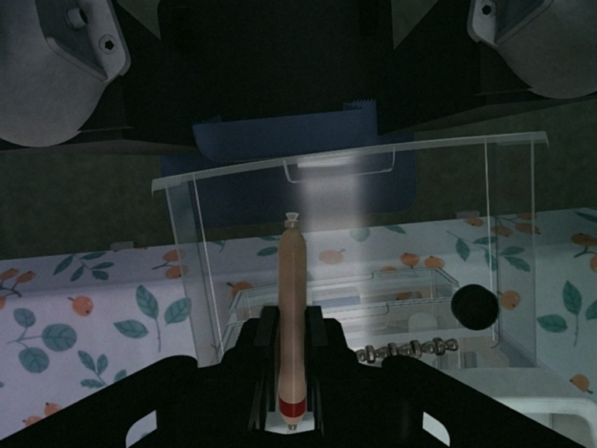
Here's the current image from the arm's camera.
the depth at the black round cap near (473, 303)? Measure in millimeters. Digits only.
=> 263
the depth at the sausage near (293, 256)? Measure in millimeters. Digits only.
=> 140
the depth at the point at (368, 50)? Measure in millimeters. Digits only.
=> 999
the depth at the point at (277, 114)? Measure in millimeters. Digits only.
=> 1024
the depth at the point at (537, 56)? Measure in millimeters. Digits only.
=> 325
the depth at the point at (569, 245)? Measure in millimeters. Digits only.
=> 411
